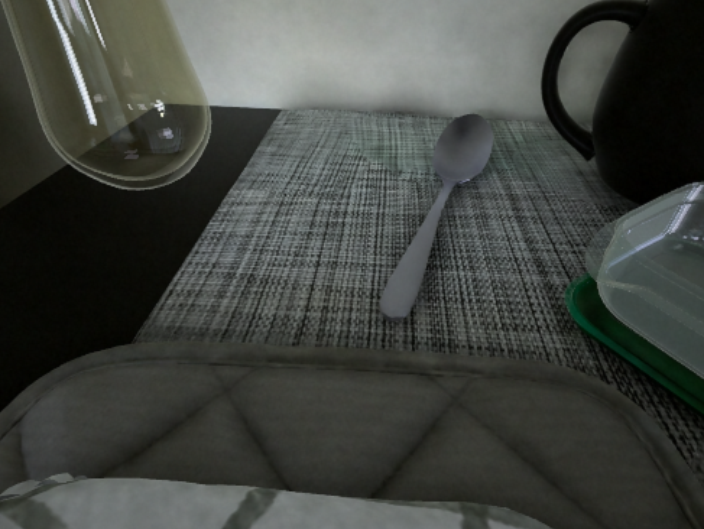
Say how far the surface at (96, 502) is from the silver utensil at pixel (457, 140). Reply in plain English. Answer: About 26.1 cm apart.
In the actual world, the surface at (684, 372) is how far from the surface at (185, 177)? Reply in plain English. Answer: Around 27.3 cm.
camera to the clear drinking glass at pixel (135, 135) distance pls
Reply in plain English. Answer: About 20.4 cm.
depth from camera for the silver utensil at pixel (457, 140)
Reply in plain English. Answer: The camera is 26.7 cm from the silver utensil at pixel (457, 140).
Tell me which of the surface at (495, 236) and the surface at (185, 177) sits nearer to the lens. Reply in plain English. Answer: the surface at (495, 236)
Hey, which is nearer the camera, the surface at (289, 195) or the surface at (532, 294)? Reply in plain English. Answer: The closer one is the surface at (532, 294).
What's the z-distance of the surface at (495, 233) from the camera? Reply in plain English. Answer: It's 20.8 cm away.
